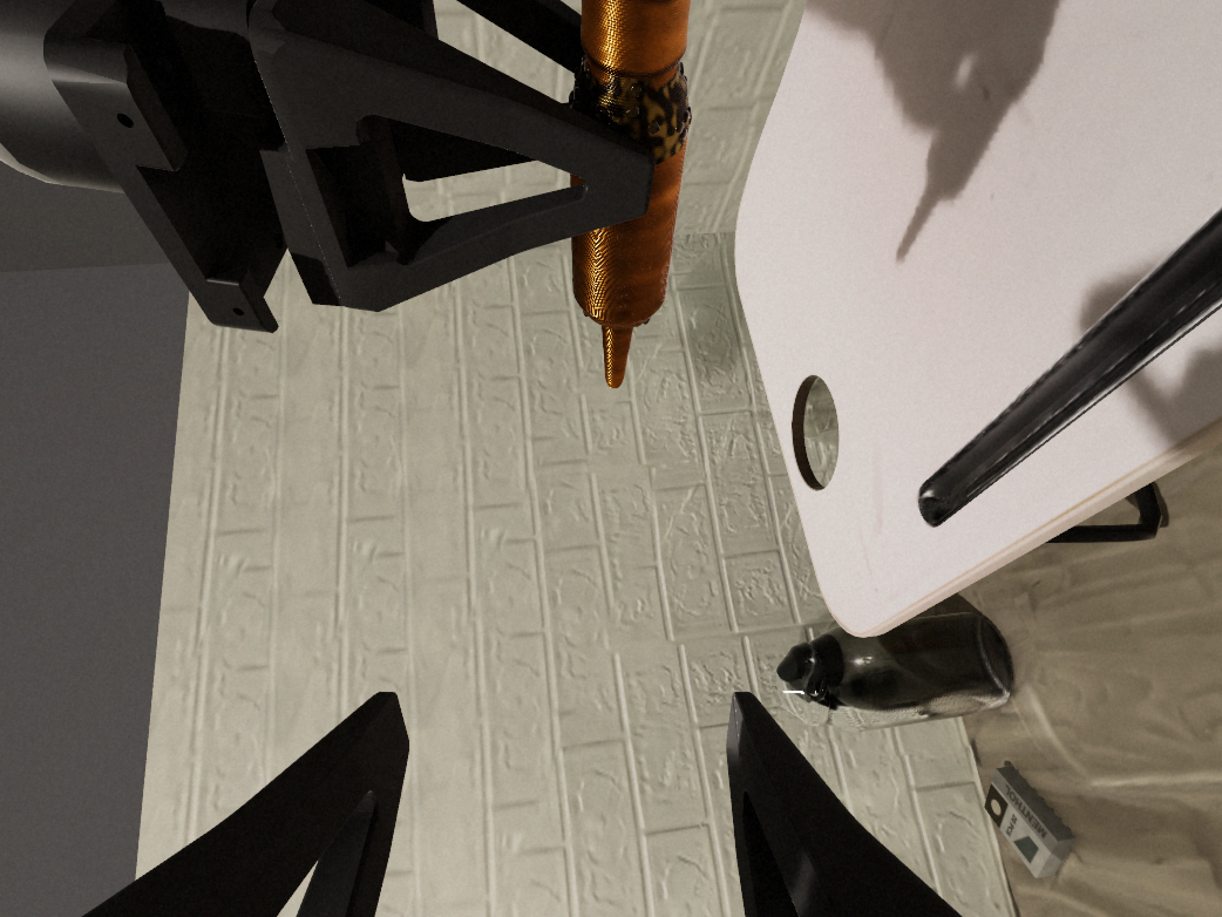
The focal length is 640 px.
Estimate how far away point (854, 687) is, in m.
0.655
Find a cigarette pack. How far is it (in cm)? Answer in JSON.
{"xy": [1040, 829], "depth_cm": 62.8}
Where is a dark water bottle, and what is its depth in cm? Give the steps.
Position in the image: (930, 663)
Opposite edges: (791, 688), (1007, 654)
Apparent size = √((1007 - 791)² + (688 - 654)²) = 219 px
Real size ≈ 22.7 cm
Distance = focal length · real size / apparent size = 640 · 22.7 / 219 = 66.3 cm
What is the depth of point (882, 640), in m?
0.676
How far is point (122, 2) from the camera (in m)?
0.112
